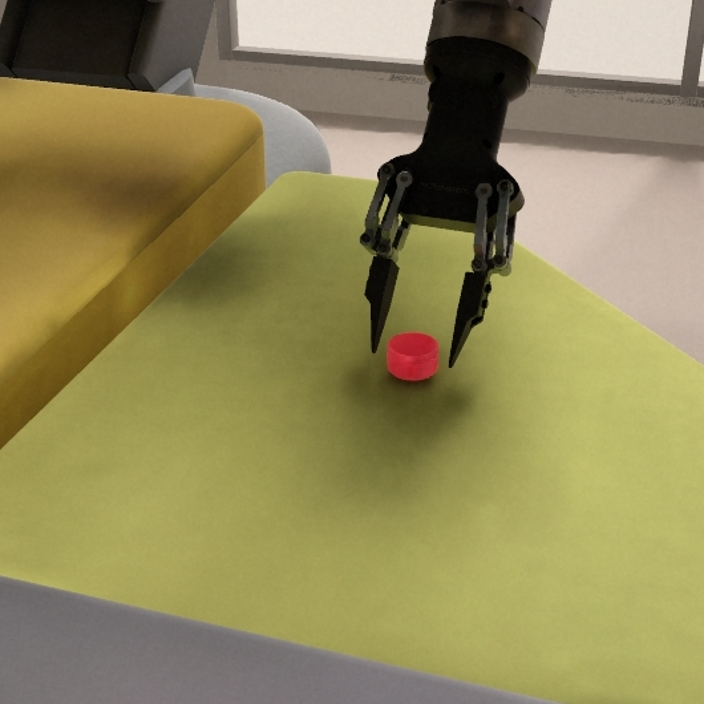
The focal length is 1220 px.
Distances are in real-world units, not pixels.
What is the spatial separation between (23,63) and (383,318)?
34.62 inches

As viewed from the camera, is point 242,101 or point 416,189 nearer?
point 416,189

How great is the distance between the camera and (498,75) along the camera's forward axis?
772 millimetres

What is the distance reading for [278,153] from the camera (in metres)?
1.52

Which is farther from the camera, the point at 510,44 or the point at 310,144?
the point at 310,144

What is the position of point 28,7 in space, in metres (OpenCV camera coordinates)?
(-0.401, -0.427, 1.512)

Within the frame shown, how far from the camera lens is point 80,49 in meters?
1.47

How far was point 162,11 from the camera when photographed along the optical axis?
145.8 cm

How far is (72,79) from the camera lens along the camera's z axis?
1480mm

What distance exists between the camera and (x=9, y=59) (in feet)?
4.88

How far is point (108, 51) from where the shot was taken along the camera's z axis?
1.46 m

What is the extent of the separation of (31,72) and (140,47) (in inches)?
5.82

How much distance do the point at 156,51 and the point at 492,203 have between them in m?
0.81

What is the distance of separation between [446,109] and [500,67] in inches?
1.64

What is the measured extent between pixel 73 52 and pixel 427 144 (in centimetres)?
82.6

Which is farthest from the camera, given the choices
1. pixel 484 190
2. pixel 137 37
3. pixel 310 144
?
pixel 310 144

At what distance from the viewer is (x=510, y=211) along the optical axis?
0.77m

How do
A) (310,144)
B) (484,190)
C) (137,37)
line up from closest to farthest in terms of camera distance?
(484,190) < (137,37) < (310,144)

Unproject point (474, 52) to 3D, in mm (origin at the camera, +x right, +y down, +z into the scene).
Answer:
(76, -186, 760)

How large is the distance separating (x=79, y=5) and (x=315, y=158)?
344 mm

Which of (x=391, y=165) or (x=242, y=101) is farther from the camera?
(x=242, y=101)

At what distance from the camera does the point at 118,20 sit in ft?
4.82

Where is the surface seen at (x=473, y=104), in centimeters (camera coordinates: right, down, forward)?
(7.6, -15.5, 76.6)
